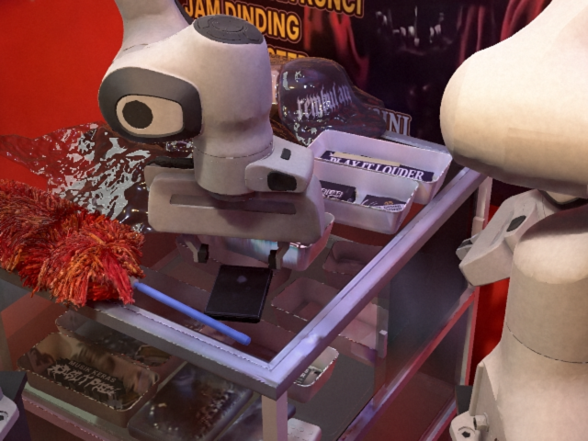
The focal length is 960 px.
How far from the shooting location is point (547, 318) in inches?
31.46

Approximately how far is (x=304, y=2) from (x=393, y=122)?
245mm

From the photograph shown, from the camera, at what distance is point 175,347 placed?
3.483ft

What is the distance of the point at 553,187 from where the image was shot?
74.8 cm

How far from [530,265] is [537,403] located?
0.411ft

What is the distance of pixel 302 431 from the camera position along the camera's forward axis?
122.2cm

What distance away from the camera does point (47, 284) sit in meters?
1.09

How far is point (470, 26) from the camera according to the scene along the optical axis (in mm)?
1419

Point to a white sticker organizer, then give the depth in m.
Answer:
[375,184], 1.293 m

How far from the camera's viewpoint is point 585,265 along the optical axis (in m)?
0.76

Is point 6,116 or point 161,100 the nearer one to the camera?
point 161,100

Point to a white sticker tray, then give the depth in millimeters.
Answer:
(333, 140), 1397 millimeters

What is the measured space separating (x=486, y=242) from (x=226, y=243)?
36.2 centimetres

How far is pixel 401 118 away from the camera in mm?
1566

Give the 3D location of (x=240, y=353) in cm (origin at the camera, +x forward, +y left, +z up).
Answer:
(104.5, 5.9, -14.5)

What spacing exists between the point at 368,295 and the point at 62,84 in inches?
30.44

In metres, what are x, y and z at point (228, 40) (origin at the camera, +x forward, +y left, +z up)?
(0.943, 0.065, 0.177)

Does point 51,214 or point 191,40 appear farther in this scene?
point 51,214
